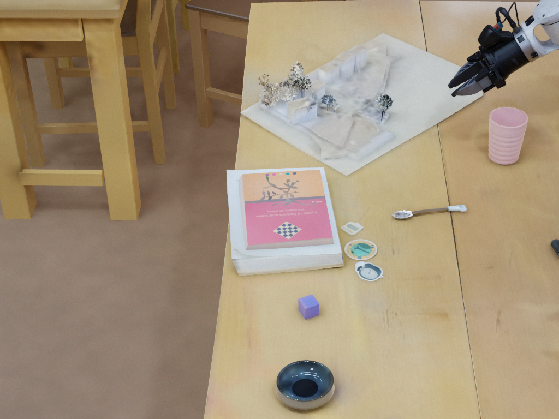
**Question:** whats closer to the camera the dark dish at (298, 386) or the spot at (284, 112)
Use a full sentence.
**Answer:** Between the dark dish at (298, 386) and the spot at (284, 112), the one more in the foreground is the dark dish at (298, 386).

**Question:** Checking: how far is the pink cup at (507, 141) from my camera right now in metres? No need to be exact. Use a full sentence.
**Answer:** The photo places the pink cup at (507, 141) at a depth of 2.3 m.

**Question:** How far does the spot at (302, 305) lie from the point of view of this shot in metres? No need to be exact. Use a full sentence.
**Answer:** The spot at (302, 305) appears at a camera distance of 2.0 m.

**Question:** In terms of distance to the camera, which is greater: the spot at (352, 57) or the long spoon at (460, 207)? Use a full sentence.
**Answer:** When the spot at (352, 57) and the long spoon at (460, 207) are compared by camera distance, the farther is the spot at (352, 57).

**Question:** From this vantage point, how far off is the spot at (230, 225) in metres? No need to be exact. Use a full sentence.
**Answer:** Seen from the camera, the spot at (230, 225) lies at a depth of 2.2 m.

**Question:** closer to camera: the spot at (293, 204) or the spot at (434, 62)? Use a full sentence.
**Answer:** Of the spot at (293, 204) and the spot at (434, 62), the lower depth value goes to the spot at (293, 204).

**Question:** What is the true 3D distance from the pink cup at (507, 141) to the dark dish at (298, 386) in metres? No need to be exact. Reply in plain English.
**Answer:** Straight-line distance, the pink cup at (507, 141) to the dark dish at (298, 386): 0.8 m.

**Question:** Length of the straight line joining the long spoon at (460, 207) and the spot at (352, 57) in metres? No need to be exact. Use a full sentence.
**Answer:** The distance separating the long spoon at (460, 207) and the spot at (352, 57) is roughly 0.6 m.

